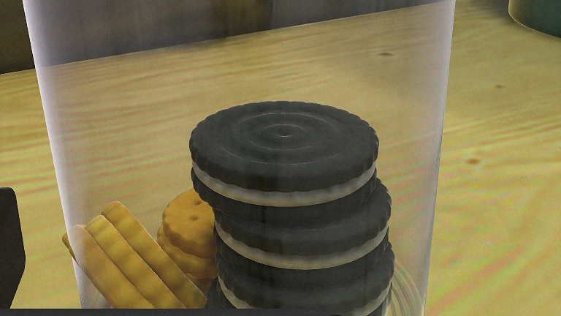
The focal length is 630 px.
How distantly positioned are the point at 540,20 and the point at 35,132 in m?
0.314

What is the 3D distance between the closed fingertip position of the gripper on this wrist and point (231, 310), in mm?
82

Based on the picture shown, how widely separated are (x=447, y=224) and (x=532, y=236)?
25 millimetres

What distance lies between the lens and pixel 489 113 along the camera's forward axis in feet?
0.936

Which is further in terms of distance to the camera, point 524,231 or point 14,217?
point 524,231

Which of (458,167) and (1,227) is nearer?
(1,227)

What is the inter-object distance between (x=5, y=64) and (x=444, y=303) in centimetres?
26.7

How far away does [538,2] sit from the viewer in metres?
0.404

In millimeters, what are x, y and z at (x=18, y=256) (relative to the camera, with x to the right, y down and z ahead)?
(-42, 16, 102)

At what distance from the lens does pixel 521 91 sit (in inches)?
12.27

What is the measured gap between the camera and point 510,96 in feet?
0.998

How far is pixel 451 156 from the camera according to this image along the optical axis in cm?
24.5

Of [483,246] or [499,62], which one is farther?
[499,62]

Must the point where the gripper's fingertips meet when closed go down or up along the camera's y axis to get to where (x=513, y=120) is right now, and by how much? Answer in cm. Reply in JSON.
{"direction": "up", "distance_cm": 2.6}

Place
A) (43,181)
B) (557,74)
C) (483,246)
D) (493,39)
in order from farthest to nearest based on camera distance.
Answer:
(493,39)
(557,74)
(43,181)
(483,246)

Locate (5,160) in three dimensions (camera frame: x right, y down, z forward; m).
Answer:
(-0.104, 0.001, 0.240)

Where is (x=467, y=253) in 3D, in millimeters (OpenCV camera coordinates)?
(55, 28, 186)

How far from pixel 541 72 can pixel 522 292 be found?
0.203m

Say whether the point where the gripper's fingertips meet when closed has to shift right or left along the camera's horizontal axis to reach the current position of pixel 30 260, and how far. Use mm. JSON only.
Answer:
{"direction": "left", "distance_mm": 74}

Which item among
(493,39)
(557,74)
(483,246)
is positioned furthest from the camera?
(493,39)

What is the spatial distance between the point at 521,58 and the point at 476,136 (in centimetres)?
12.4

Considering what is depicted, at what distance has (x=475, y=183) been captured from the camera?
8.84 inches

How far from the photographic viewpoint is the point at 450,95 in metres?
0.306

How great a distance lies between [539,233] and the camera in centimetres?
19.5

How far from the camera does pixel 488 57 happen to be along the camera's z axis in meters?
0.362

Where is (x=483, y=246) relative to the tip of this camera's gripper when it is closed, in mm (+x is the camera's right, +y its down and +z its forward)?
(58, 17, 87)

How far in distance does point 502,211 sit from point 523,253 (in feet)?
0.078
